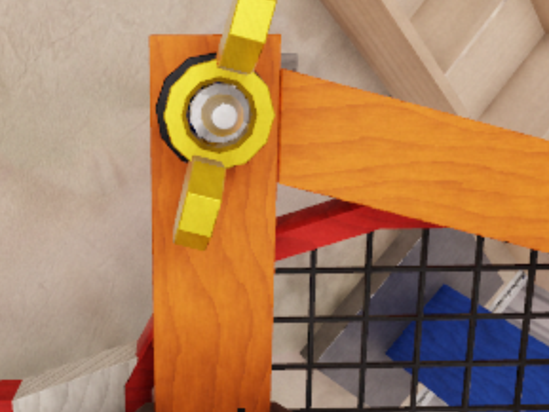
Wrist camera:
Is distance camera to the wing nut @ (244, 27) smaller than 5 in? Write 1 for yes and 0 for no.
1

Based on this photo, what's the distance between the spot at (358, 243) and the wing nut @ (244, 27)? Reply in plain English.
Around 13.0 in.

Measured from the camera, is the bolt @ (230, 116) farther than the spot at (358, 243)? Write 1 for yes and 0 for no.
0

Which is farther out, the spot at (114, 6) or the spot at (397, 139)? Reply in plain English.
Looks like the spot at (114, 6).

